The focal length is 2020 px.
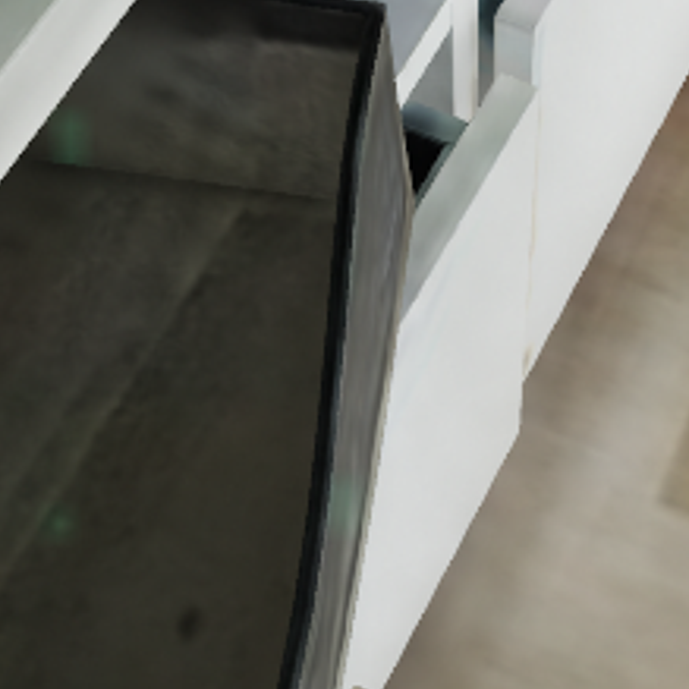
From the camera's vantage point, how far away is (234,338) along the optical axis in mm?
616

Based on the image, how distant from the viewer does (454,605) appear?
1.01m

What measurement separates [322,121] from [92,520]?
0.13 meters

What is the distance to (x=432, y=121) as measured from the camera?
2.392 feet

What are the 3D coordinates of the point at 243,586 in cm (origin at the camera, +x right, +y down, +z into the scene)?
(-2.8, 6.9, 57.8)

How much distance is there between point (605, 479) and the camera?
104.6cm

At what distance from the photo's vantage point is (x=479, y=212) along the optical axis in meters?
0.70

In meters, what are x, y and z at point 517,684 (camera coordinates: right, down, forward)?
(0.085, 0.166, 0.991)

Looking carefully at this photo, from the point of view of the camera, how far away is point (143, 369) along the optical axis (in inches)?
24.06

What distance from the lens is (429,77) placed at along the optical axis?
2.447 feet

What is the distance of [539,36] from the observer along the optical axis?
0.73 m

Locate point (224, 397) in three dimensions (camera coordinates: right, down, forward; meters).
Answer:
(-0.035, 0.016, 0.606)

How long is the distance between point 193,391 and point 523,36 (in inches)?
8.00

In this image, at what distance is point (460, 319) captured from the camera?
737mm
